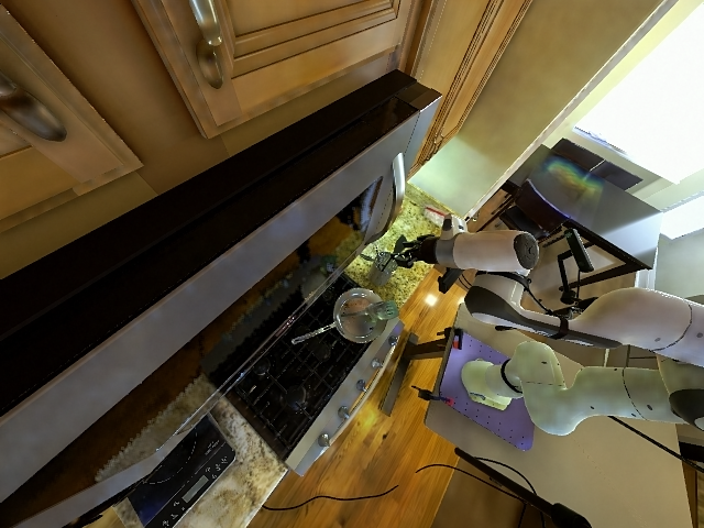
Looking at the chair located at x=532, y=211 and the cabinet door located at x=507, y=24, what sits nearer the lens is the cabinet door.
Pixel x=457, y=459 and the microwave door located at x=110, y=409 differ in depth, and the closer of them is the microwave door located at x=110, y=409.
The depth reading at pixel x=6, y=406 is 0.129 m.
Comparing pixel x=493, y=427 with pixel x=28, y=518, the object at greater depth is pixel x=493, y=427.
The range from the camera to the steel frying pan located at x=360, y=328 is 1.051 m.
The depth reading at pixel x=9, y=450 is 0.139 m.
